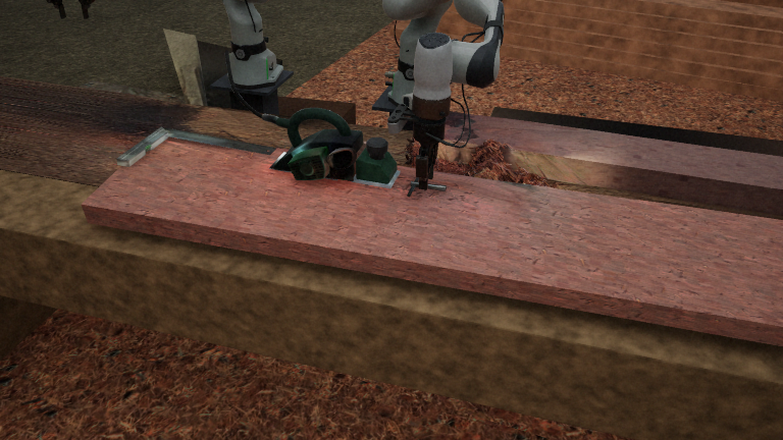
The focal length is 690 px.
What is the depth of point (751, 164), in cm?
185.1
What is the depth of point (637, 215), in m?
1.615
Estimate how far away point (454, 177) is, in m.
1.759
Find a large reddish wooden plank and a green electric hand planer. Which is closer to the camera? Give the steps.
Large reddish wooden plank: at (690, 278), depth ≈ 140.4 cm
Green electric hand planer: at (366, 168), depth ≈ 169.5 cm
Compare the depths: 140.4 < 169.5
Answer: large reddish wooden plank
